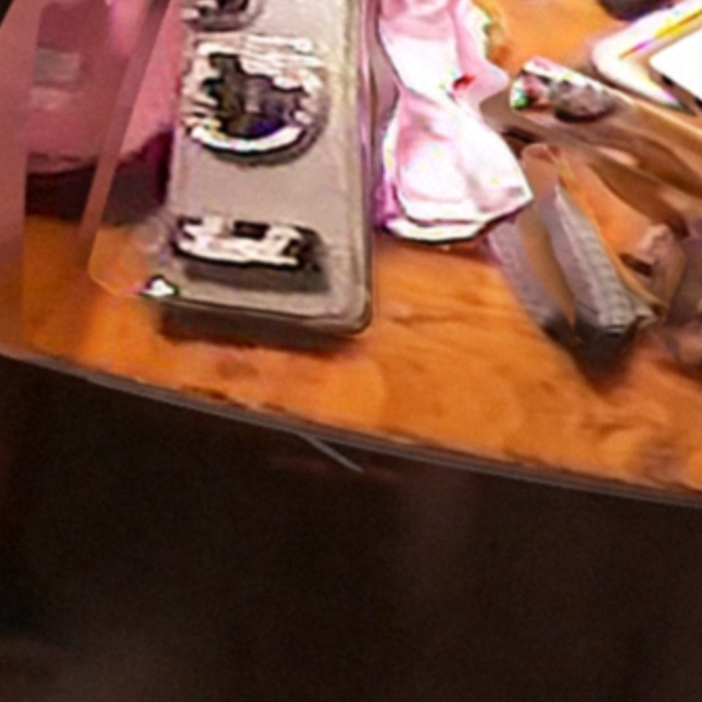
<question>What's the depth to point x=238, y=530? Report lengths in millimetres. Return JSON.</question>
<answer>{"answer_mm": 1055}</answer>
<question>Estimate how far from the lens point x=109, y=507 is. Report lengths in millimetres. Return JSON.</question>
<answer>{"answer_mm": 1108}</answer>
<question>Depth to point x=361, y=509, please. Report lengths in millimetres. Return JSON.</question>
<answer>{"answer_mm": 1025}</answer>
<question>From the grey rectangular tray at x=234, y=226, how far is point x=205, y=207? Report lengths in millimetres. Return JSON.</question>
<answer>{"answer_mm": 15}</answer>
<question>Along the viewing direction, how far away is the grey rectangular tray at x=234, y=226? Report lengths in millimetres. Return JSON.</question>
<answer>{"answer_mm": 273}</answer>
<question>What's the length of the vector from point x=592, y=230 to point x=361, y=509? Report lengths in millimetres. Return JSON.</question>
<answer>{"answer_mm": 816}</answer>
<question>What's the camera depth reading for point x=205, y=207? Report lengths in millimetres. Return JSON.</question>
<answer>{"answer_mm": 279}</answer>
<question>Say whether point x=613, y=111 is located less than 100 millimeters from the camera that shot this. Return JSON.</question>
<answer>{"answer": false}</answer>
